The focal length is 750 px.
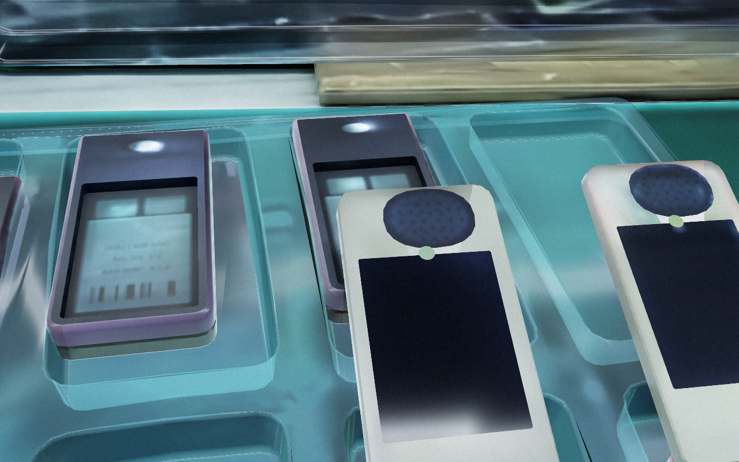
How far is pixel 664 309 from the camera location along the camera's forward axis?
0.238m

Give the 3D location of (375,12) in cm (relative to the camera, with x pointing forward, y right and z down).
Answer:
(38.2, 0.3, -11.1)

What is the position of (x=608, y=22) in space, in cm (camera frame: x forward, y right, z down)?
(39.8, 12.7, -11.1)

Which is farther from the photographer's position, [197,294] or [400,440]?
[197,294]

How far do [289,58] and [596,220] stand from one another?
194mm

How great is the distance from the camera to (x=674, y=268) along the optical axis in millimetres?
247

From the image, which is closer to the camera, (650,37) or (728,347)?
(728,347)

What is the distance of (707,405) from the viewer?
222mm

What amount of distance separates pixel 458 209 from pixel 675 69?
0.715 feet

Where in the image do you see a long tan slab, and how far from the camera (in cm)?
[629,81], 38.7 cm

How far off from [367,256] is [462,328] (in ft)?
0.121

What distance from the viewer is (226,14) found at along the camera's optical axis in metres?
0.374

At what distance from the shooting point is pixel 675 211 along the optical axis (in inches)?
10.21

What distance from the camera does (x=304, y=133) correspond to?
0.319m

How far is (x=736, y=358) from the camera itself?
23.1 centimetres

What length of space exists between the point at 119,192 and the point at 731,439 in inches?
8.98

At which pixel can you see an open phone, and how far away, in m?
(476, 380), 0.216 m

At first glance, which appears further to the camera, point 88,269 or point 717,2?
point 717,2

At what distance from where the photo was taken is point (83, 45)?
373 millimetres
